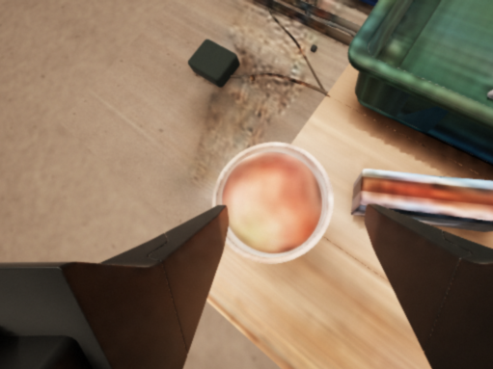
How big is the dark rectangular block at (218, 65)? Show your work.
True size ~ 16.3 cm
Opposite edges: (195, 51), (233, 74)
Apparent size = sqrt((233 - 195)**2 + (74 - 51)**2) = 44 px
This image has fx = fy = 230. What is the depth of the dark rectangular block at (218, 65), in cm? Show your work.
Depth = focal length * true size / apparent size = 230 * 16.3 / 44 = 85.2 cm
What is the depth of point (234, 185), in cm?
15.1
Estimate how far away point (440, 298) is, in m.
0.07
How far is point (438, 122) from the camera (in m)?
0.24
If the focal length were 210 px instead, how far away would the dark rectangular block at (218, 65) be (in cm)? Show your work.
Depth = focal length * true size / apparent size = 210 * 16.3 / 44 = 77.8 cm
